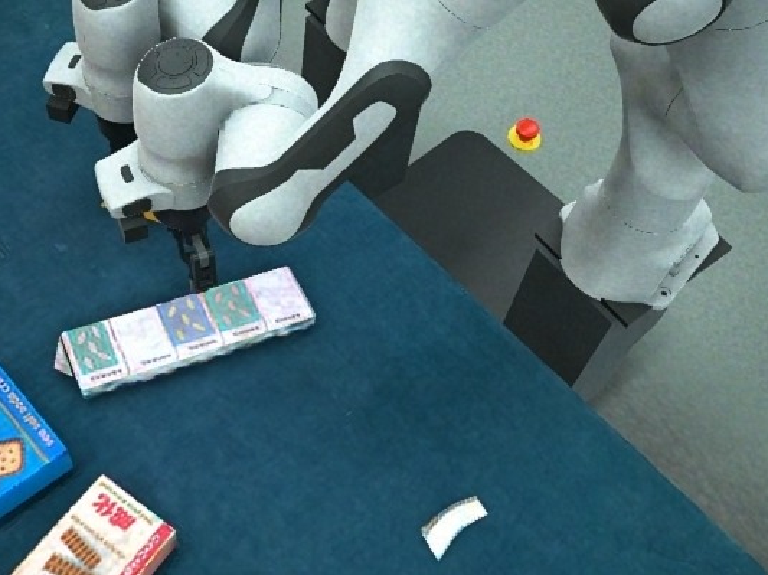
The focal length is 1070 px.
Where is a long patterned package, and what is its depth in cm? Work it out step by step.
Position in the image: (255, 303)
Edges: (72, 366), (305, 295)
Apparent size = √((305 - 72)² + (366 - 295)²) = 244 px
Real size ≈ 28.8 cm
Distance from the camera = focal length × real size / apparent size = 1070 × 28.8 / 244 = 126.3 cm
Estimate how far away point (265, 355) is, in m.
1.294
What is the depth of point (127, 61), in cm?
110.5
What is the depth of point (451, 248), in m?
2.070
